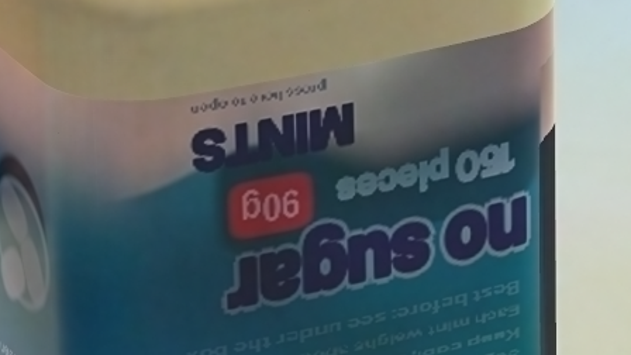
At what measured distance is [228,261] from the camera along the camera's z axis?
495mm

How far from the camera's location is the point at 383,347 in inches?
19.93

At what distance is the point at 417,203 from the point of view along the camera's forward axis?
0.502 metres

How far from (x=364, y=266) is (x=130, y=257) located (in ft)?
0.086

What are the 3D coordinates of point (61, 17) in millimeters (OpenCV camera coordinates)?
(-26, -16, 485)

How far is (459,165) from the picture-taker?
1.650 ft

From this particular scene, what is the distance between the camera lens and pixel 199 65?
0.486 metres

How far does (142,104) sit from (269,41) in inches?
0.58

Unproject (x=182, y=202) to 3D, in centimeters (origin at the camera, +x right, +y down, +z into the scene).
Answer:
(-1.4, 0.3, 49.0)

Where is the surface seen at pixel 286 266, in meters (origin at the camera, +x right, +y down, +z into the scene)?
(-0.003, 0.009, 0.498)

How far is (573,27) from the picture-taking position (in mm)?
730

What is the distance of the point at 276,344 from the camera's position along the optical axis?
1.642 ft

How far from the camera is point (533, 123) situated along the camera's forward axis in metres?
0.507

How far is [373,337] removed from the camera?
0.505 meters
